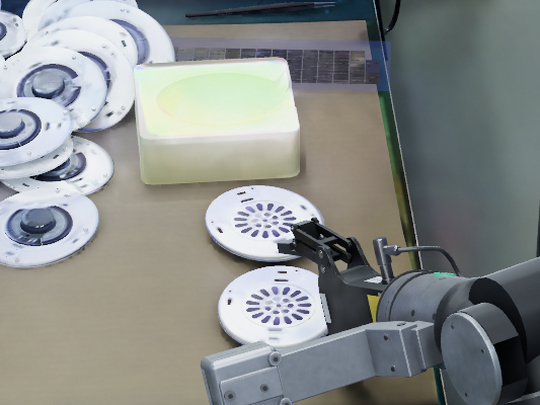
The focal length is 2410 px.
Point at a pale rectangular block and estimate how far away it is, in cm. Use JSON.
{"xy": [185, 143], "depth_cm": 180.3}
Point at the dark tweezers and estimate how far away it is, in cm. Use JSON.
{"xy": [259, 9], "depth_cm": 204.4}
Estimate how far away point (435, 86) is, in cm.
333.1
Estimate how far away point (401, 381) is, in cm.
162.6
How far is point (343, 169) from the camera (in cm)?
184.2
